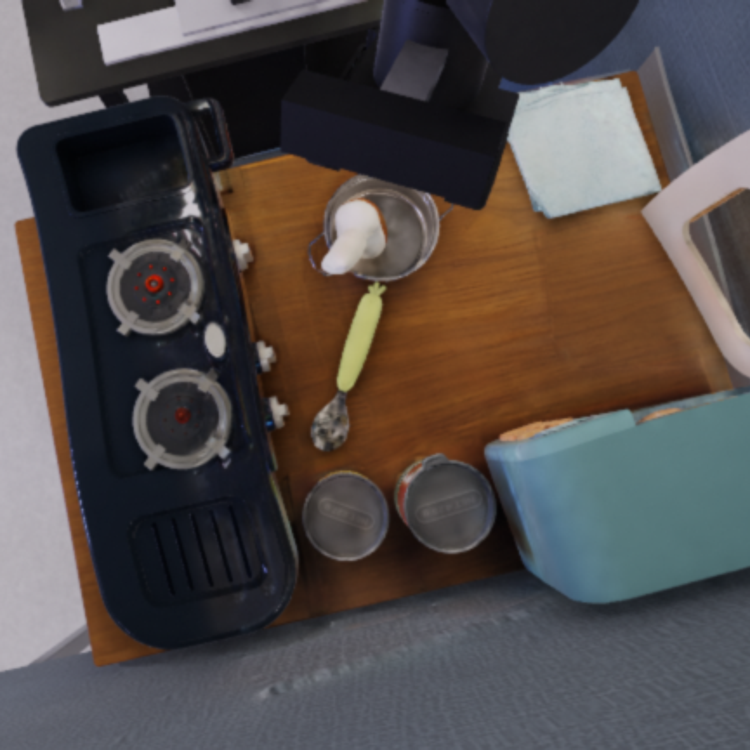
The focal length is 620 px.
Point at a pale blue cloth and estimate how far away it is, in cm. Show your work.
Location: (561, 153)
Edges: (515, 160), (640, 129)
Apparent size = sqrt((640 - 515)^2 + (160 - 129)^2) = 129 px
Physical size ≈ 11.3 cm
Depth = focal length * physical size / apparent size = 620 * 11.3 / 129 = 54.3 cm
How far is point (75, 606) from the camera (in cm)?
120.7
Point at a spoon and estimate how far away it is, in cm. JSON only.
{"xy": [327, 422], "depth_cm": 54.4}
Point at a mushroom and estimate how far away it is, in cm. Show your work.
Location: (358, 224)
Edges: (336, 233), (385, 246)
Apparent size = sqrt((385 - 336)^2 + (246 - 233)^2) = 51 px
Physical size ≈ 4.4 cm
Depth = focal length * physical size / apparent size = 620 * 4.4 / 51 = 53.5 cm
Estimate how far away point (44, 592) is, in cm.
121.3
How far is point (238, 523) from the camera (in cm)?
49.9
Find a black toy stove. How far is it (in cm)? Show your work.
Location: (162, 275)
Edges: (121, 104), (216, 642)
Apparent size = sqrt((216 - 121)^2 + (642 - 104)^2) = 546 px
Physical size ≈ 45.7 cm
Depth = focal length * physical size / apparent size = 620 * 45.7 / 546 = 51.9 cm
